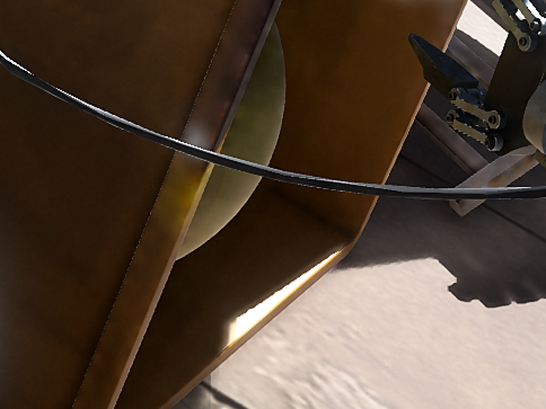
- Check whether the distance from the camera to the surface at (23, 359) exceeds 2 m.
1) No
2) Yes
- 1
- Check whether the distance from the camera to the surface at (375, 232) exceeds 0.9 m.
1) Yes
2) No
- 1
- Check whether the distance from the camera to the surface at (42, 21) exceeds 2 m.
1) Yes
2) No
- 2
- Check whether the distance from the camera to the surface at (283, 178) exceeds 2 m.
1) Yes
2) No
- 2
